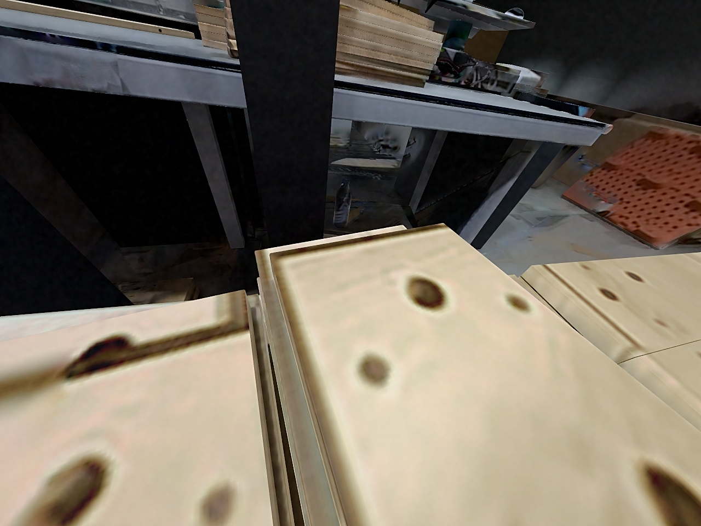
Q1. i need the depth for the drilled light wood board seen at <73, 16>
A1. about 57.0 cm

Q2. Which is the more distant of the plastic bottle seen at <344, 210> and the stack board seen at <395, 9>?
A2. the plastic bottle

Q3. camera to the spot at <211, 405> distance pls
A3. about 6.8 cm

